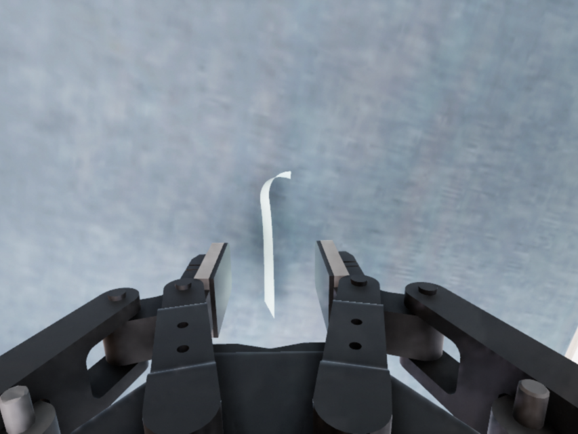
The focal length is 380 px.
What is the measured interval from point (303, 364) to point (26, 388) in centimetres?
5.6

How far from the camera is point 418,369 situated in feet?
0.35

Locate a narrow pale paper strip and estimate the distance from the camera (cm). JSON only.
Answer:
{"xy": [269, 251], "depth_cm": 17.9}

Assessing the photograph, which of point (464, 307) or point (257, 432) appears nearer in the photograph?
point (257, 432)

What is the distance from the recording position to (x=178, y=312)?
0.292ft

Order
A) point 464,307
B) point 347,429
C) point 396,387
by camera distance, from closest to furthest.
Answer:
point 347,429
point 396,387
point 464,307

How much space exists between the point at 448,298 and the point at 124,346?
0.301ft

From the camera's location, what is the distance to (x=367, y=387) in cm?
6.2

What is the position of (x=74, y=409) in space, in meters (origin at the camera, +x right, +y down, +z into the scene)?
(-0.051, 0.046, 0.087)

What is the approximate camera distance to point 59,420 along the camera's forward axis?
8.3cm

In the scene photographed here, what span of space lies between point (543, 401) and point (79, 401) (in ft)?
0.33

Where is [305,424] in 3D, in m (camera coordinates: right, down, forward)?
(0.003, 0.035, 0.064)

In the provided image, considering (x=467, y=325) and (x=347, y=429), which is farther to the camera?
(x=467, y=325)

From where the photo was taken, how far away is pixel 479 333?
90 millimetres

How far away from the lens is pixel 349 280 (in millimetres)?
116

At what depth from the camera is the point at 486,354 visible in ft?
0.28

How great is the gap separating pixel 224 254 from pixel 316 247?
3.7 centimetres

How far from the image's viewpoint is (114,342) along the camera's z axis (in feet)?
0.34
